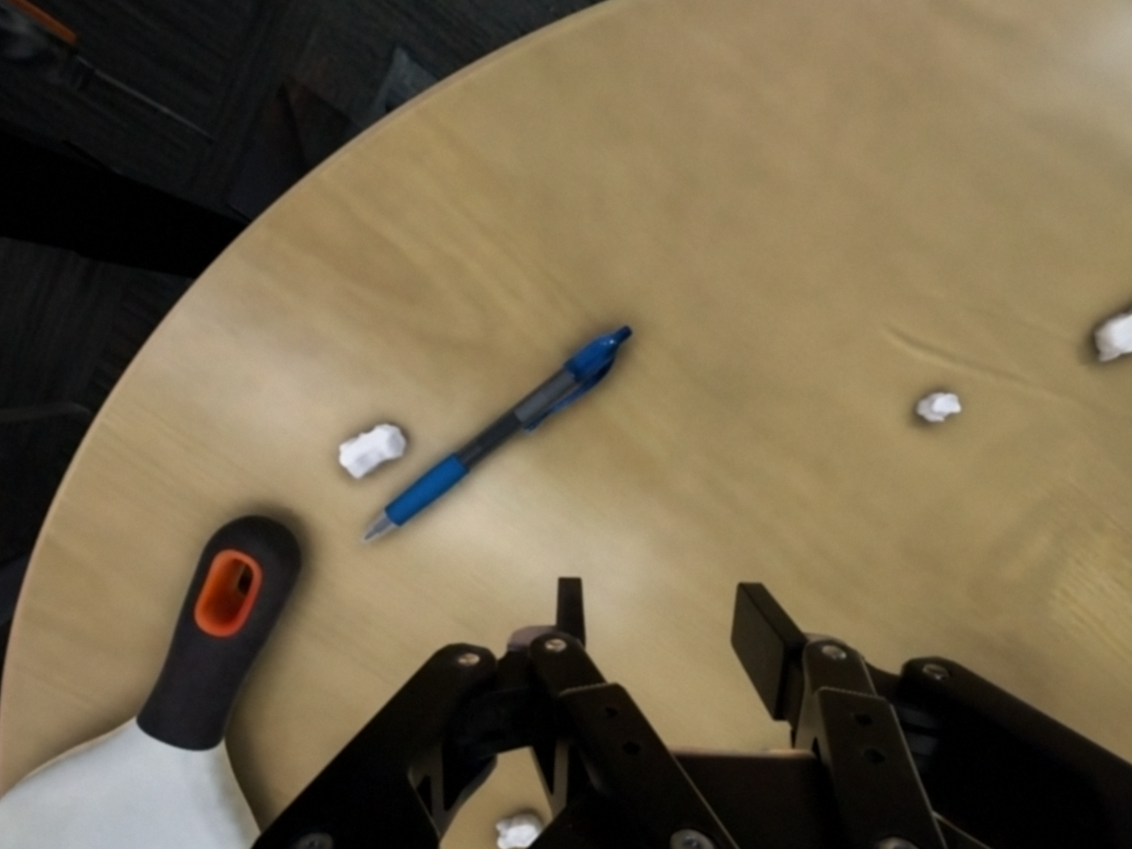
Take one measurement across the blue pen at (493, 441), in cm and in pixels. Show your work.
True size ≈ 14.2 cm
Edge pixels: (366, 544), (631, 332)
Size in pixels = √((631 - 366)² + (544 - 332)²) = 339 px
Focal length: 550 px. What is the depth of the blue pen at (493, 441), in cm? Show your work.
Distance = focal length × true size / size in pixels = 550 × 14.2 / 339 = 23.0 cm
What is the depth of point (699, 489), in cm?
24.2
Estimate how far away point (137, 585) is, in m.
0.25
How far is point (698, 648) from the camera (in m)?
0.26
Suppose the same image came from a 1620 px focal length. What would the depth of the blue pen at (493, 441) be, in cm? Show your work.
Distance = focal length × true size / size in pixels = 1620 × 14.2 / 339 = 67.9 cm
